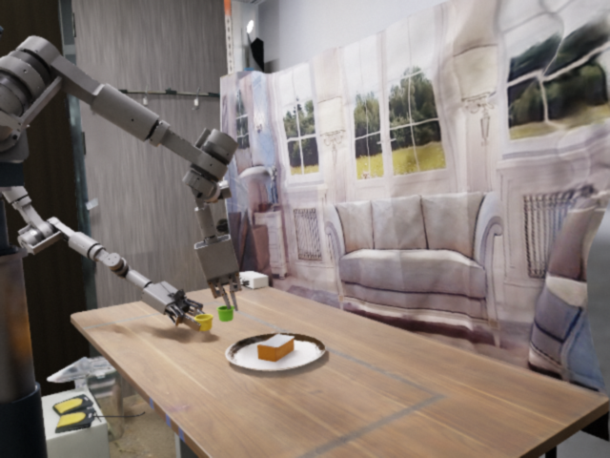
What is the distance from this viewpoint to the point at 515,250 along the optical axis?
3.904 ft

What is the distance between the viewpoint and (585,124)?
1.085m

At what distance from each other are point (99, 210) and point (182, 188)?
0.514m

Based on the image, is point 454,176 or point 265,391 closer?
point 265,391

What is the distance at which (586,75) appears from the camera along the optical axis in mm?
1076

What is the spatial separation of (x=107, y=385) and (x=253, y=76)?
5.498ft

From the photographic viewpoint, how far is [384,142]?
146.1 centimetres

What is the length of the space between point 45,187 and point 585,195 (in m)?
2.578

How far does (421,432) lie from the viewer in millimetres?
947

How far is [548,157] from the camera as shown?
1.122 m

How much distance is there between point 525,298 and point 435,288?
0.285 metres

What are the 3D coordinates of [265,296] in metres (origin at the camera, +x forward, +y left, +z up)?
(1.973, 0.151, -0.257)

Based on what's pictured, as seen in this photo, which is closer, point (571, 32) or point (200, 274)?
point (571, 32)

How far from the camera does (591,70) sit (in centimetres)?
106.2

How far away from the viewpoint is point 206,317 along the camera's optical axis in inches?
60.12

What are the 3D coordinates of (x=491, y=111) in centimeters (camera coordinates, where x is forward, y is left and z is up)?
(123.3, -44.6, 28.2)
